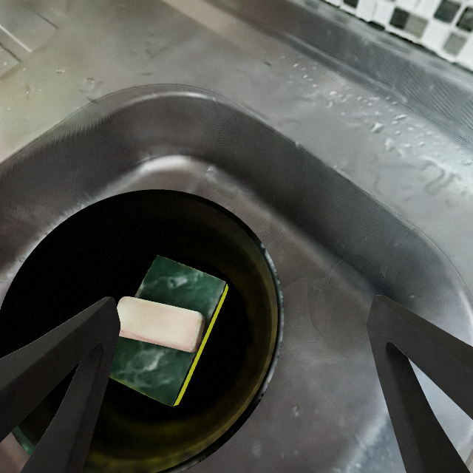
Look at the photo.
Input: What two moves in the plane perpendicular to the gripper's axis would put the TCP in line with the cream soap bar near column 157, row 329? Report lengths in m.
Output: It's 0.068 meters left and 0.126 meters down.
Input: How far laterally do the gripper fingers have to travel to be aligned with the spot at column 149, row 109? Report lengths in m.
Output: It comes to 0.095 meters left.
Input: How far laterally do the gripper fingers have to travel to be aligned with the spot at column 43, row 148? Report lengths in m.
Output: It comes to 0.183 meters left.
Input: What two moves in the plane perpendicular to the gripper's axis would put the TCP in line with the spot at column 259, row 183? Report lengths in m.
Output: Go 0.020 meters right and 0.058 meters down.
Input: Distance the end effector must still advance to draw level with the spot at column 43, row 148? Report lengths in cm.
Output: Estimated 22.0 centimeters.
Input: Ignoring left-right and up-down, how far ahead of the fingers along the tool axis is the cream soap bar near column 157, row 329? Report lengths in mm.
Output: 108 millimeters along the approach axis.
